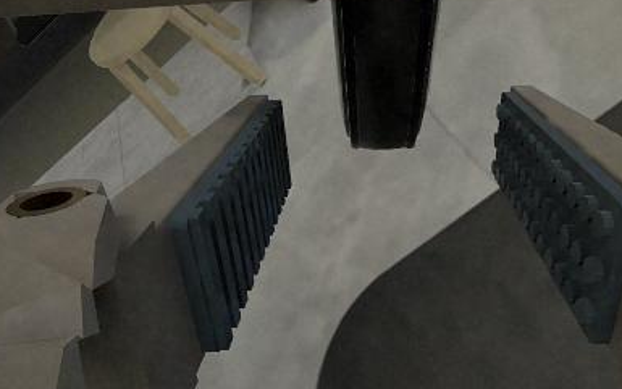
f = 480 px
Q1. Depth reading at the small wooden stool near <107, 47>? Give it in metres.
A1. About 1.250m.

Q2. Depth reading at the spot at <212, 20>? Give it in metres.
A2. About 1.445m.

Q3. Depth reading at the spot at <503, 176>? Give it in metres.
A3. About 0.090m.

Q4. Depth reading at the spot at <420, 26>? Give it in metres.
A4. About 0.077m.

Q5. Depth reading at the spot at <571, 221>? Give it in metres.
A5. About 0.060m.

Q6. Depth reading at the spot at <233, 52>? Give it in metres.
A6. About 1.282m.

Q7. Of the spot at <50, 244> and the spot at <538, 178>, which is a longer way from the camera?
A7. The spot at <538, 178>.

